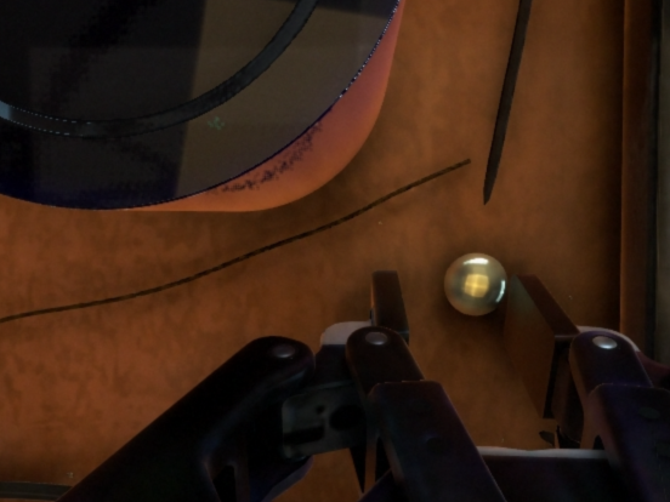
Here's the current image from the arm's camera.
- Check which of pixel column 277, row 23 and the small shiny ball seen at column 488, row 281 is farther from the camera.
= small shiny ball seen at column 488, row 281
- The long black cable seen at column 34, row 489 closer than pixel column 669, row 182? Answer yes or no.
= No.
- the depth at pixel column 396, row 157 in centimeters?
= 17.2
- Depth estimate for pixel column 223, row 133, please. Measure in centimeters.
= 7.6
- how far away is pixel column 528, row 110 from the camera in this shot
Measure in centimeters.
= 17.0
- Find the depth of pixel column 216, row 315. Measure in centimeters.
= 17.7
